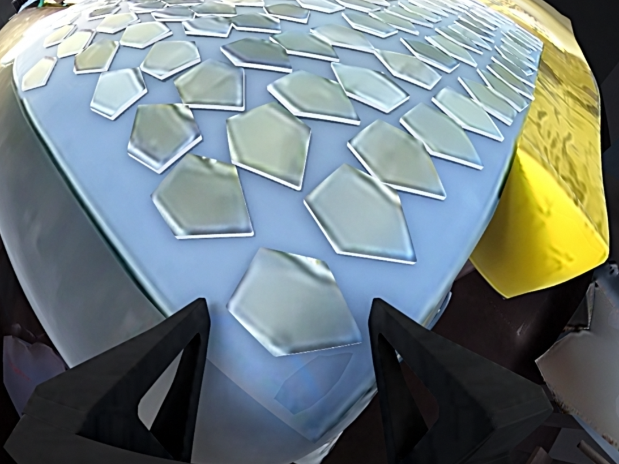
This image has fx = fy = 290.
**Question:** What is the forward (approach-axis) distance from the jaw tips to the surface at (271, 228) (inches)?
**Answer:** roughly 1.2 inches

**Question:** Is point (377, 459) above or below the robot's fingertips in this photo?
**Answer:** below

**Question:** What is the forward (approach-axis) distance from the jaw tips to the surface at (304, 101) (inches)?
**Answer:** roughly 3.3 inches

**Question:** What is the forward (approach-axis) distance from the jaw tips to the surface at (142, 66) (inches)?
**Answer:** roughly 4.6 inches

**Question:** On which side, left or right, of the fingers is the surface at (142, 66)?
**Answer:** left

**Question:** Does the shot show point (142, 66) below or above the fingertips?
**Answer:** above

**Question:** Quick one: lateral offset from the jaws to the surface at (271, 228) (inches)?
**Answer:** left 0.3 inches

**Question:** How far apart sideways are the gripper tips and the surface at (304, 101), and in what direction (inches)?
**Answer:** right 0.3 inches

